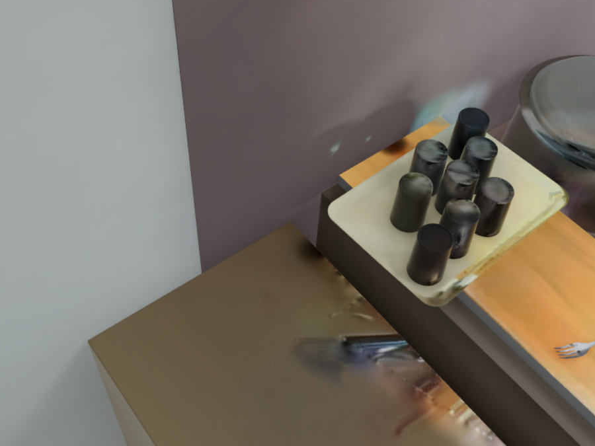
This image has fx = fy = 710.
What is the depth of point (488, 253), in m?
1.362
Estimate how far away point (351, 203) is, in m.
1.428
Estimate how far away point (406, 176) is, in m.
1.347
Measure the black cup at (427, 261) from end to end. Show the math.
Actual span ≈ 12.2 cm
Endpoints: (420, 284), (440, 224)
Apparent span = √((440 - 420)² + (284 - 224)²) = 63 px
